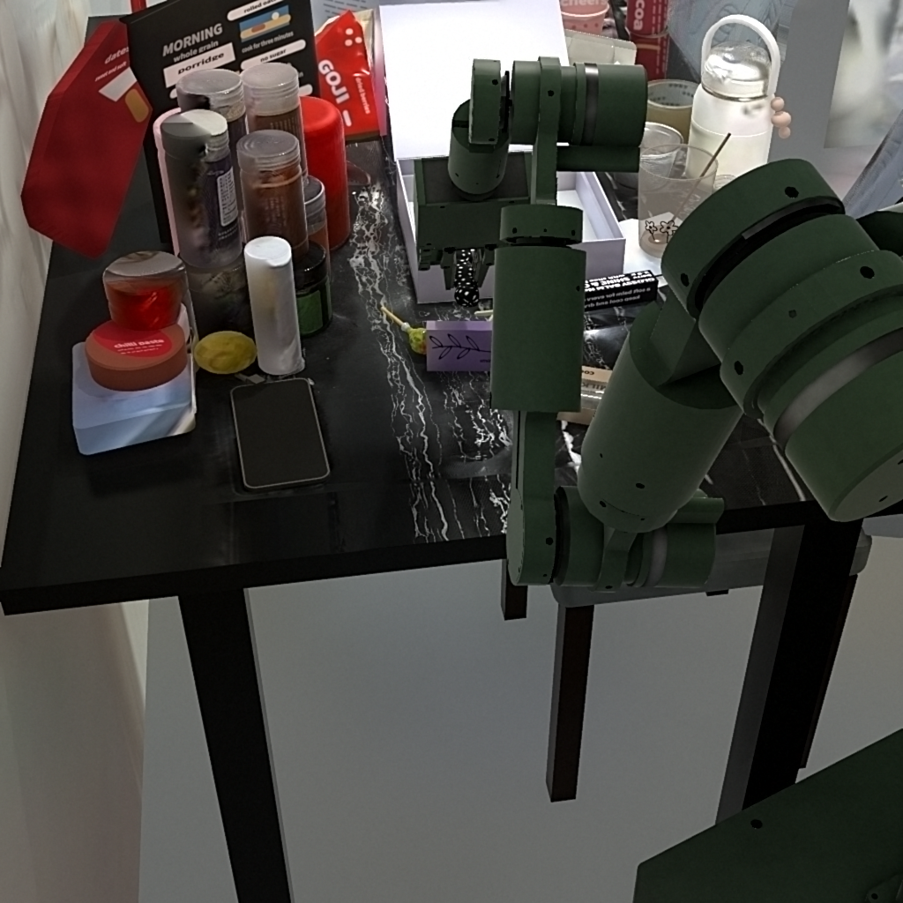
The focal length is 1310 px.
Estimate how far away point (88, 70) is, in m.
1.33
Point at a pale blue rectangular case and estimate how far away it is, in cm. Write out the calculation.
Location: (127, 423)
Edges: (72, 398), (195, 398)
Span in the image = 195 − 72 = 123 px
Actual span ≈ 11.4 cm
Depth = focal length × actual span / span in the image = 1310 × 11.4 / 123 = 121.4 cm
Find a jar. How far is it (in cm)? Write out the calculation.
Location: (213, 237)
Edges: (190, 110), (215, 267)
Span in the image = √((215 − 190)² + (267 − 110)²) = 159 px
Actual span ≈ 15.0 cm
Depth = focal length × actual span / span in the image = 1310 × 15.0 / 159 = 123.6 cm
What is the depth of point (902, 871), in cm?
133.6
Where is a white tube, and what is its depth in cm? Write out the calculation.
Location: (282, 352)
Edges: (266, 236), (280, 374)
Span in the image = √((280 − 266)² + (374 − 236)²) = 139 px
Actual span ≈ 14.0 cm
Depth = focal length × actual span / span in the image = 1310 × 14.0 / 139 = 131.9 cm
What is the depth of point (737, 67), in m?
1.51
